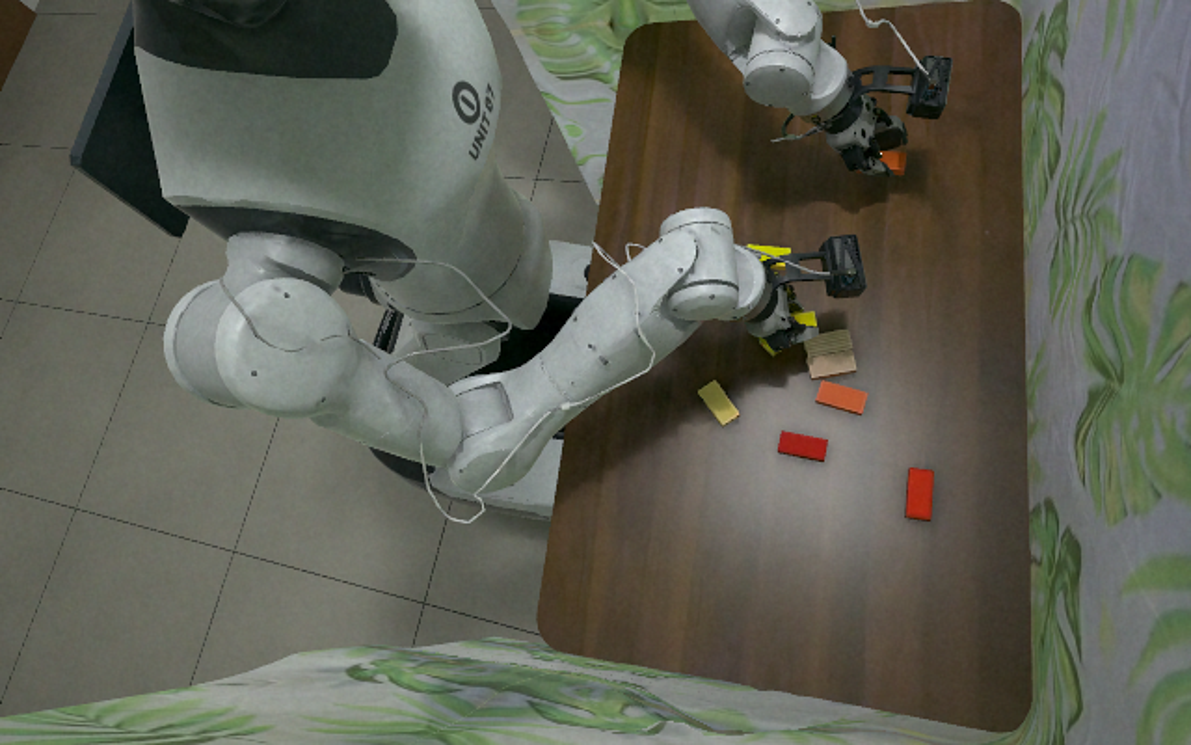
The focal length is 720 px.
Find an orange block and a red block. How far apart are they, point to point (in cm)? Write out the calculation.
Orange block: pixel (838, 399), depth ~ 94.1 cm
Red block: pixel (804, 444), depth ~ 93.6 cm
Difference in the image plane ~ 7.4 cm
Depth difference = 94.1 - 93.6 = 0.5 cm
Distance = sqrt(difference in the image plane**2 + depth difference**2) = sqrt(7.4**2 + 0.5**2) = 7.4 cm
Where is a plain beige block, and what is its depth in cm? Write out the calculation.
Location: (834, 360)
Edges: (807, 369), (853, 361)
Apparent span = sqrt((853 - 807)**2 + (369 - 361)**2) = 47 px
True span ~ 6.0 cm
Distance = focal length * true span / apparent span = 720 * 6.0 / 47 = 91.9 cm
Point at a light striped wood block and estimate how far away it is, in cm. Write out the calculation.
Location: (829, 347)
Edges: (804, 348), (850, 338)
Apparent span = sqrt((850 - 804)**2 + (348 - 338)**2) = 47 px
True span ~ 6.1 cm
Distance = focal length * true span / apparent span = 720 * 6.1 / 47 = 93.4 cm
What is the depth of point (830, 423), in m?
0.949
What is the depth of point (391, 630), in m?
1.793
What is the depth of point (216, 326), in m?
0.558
